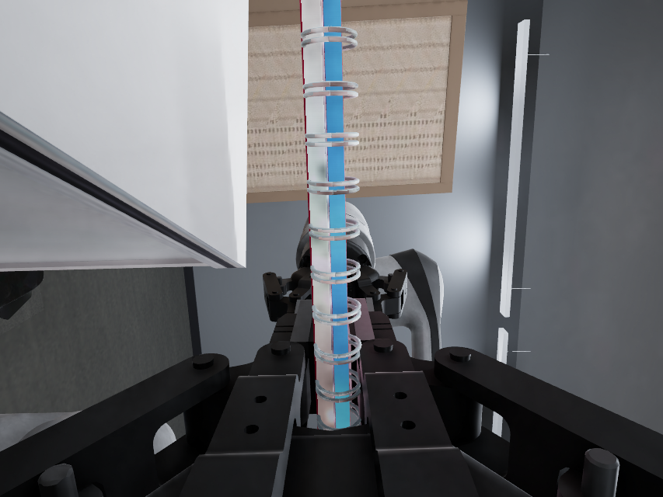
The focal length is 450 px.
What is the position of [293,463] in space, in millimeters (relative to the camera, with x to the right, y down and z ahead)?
(-6, 36, 76)

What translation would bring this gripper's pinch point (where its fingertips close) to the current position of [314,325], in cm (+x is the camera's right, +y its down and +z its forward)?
(-0.5, -0.9, -4.0)

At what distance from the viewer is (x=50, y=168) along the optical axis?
0.417 feet

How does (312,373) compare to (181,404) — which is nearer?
(181,404)

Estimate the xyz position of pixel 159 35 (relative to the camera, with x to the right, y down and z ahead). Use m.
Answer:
(-0.067, -0.084, 0.180)

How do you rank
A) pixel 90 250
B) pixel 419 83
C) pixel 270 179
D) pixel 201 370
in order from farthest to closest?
1. pixel 270 179
2. pixel 419 83
3. pixel 90 250
4. pixel 201 370

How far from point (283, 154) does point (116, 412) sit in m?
1.236

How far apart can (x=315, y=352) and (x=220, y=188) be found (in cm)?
17.7

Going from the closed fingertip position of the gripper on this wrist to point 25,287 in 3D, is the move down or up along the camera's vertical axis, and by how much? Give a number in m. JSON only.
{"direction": "down", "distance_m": 0.050}

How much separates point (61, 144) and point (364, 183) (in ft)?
4.022

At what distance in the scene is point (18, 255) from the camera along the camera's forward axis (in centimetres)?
28.8

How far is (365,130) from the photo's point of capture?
4.118 feet

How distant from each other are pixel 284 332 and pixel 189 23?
0.164m

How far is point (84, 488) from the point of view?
82 millimetres

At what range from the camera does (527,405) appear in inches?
3.48

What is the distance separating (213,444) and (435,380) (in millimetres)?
56

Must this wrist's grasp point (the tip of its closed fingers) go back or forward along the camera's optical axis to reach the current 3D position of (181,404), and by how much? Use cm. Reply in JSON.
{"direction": "back", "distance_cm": 5.6}

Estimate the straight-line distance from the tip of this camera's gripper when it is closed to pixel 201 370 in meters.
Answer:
0.056

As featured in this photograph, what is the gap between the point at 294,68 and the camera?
1.194 meters

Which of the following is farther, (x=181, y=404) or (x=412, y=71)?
(x=412, y=71)

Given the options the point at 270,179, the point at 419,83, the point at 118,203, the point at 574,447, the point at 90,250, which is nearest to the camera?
the point at 574,447

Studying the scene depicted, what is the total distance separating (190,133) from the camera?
216 mm

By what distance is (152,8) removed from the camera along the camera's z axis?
0.173 metres

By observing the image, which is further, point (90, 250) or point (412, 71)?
point (412, 71)

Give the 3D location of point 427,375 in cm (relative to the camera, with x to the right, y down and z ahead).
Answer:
(2.4, 3.1, 11.1)

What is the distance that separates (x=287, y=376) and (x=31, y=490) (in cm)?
4.5

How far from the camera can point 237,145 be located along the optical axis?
0.319m
